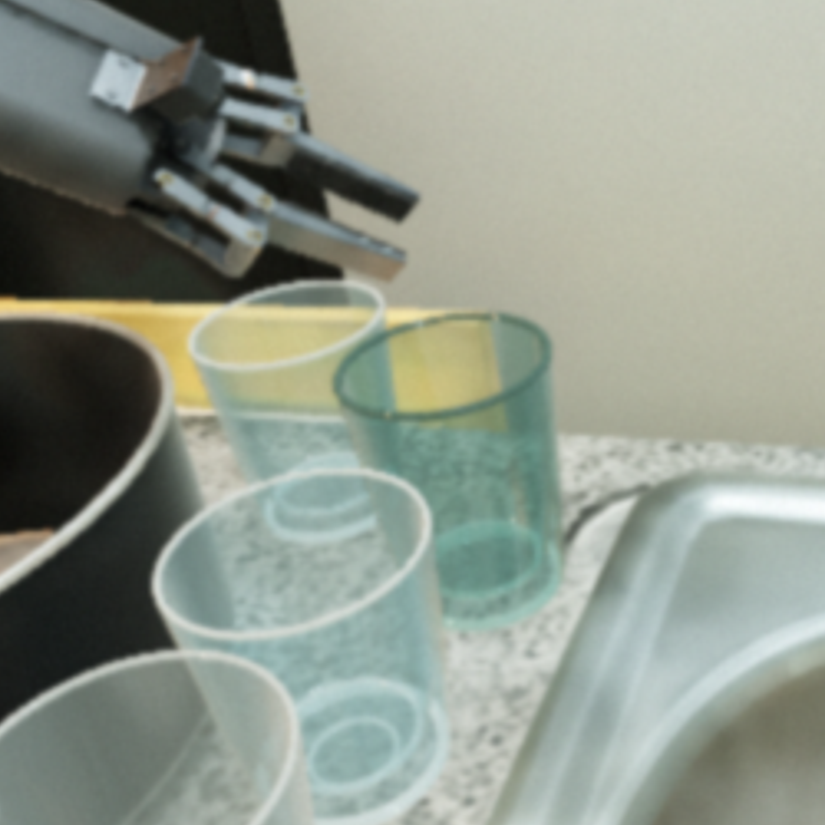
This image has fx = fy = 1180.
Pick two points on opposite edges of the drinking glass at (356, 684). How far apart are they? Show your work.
Real size ≈ 10.3 cm
Edge pixels: (257, 485), (415, 801)
Size in the image = sqrt((415 - 257)^2 + (801 - 485)^2) = 353 px
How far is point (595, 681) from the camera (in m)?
0.362
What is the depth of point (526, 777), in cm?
33.2
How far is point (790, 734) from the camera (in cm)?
37.6
